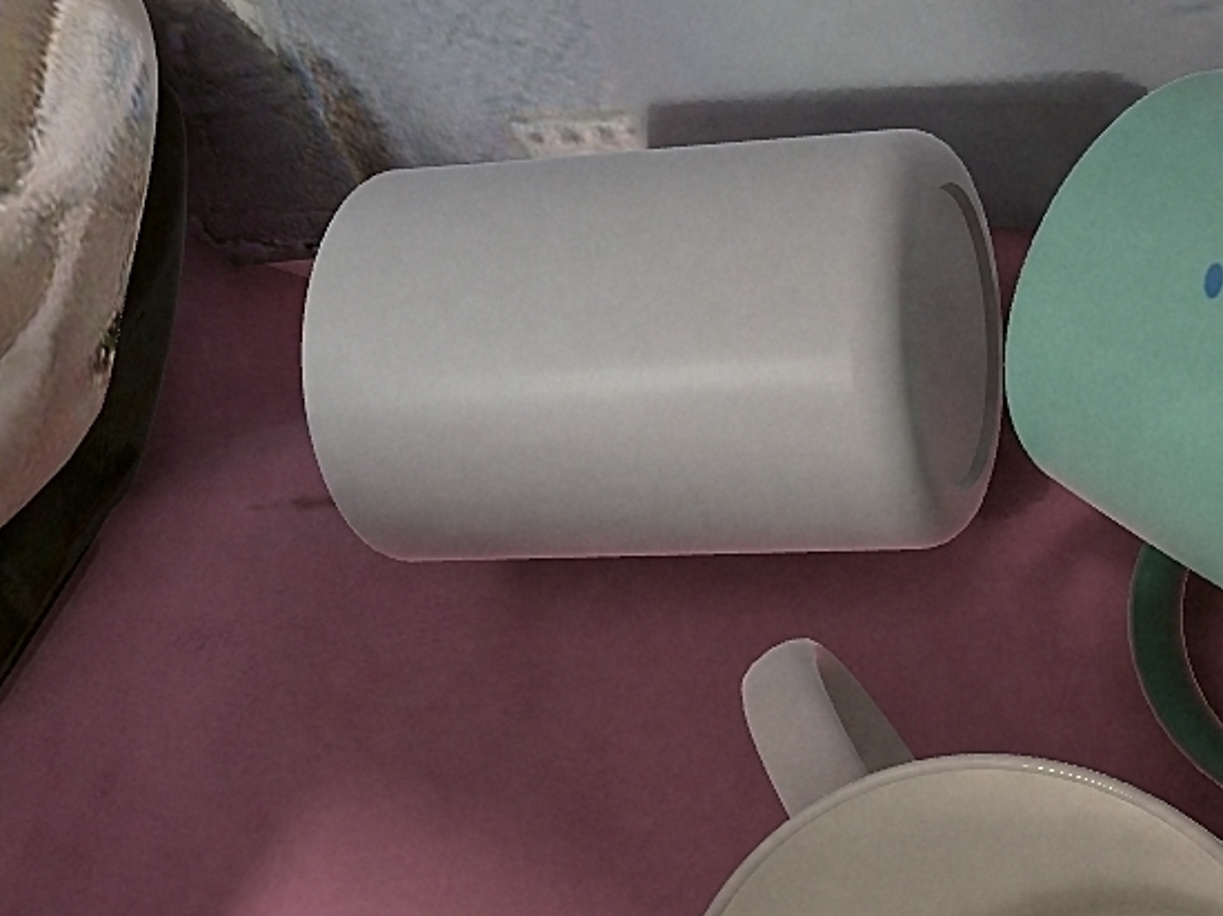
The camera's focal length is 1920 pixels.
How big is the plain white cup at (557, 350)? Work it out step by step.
Physical span ~ 13.1 cm
Edge pixels: (302, 360), (1002, 335)
Span in pixels = sqrt((1002 - 302)**2 + (360 - 335)**2) = 700 px
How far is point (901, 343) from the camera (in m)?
0.310
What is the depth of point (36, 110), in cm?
45.8
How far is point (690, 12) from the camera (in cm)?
42.8
